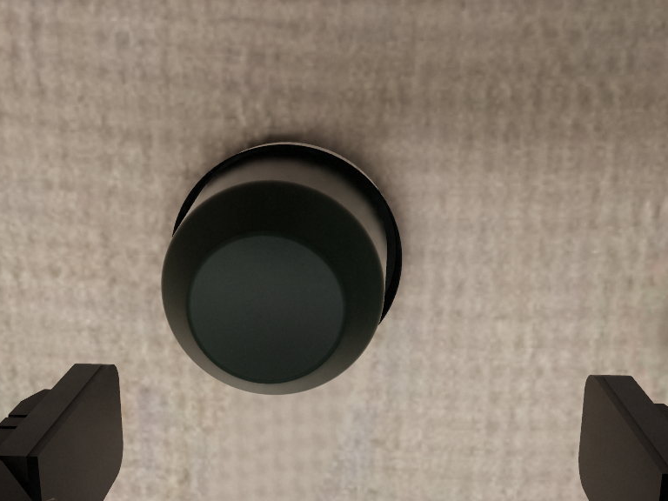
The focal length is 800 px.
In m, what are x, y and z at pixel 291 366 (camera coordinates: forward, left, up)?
(0.239, 0.013, -0.035)

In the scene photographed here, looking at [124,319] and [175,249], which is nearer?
[175,249]

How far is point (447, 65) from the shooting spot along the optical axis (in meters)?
0.283

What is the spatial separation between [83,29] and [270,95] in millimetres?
70

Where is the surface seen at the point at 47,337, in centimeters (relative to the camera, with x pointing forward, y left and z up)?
(31.4, 11.3, -3.4)

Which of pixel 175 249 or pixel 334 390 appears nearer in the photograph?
pixel 175 249

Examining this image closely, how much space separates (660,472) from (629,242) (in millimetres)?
203

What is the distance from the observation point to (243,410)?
1.050 ft

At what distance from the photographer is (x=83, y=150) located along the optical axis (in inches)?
11.57

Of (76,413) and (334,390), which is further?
(334,390)

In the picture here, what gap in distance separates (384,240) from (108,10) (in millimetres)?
127

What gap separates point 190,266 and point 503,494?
0.173 m

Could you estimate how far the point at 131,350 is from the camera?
1.032 feet

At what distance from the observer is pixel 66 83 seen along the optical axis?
288 mm

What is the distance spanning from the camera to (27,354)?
31.6 cm

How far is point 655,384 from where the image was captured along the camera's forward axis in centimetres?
31.3

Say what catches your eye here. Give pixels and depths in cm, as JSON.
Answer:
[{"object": "black dice cup", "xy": [243, 266], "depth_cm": 23.1}]

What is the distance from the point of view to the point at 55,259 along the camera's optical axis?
30.5cm
